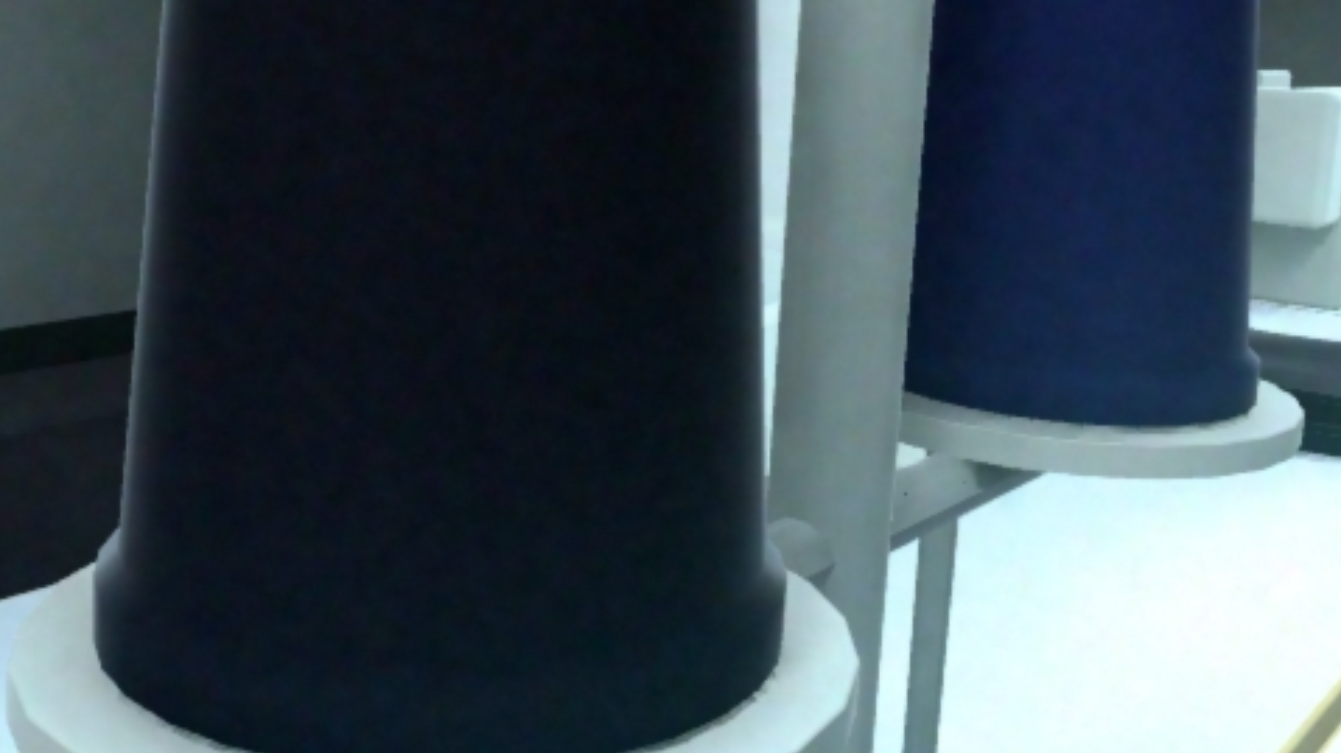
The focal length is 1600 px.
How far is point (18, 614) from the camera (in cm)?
74.9
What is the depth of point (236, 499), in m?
0.12
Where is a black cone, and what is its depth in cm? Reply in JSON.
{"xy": [446, 76], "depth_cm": 11.5}
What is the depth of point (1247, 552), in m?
0.93
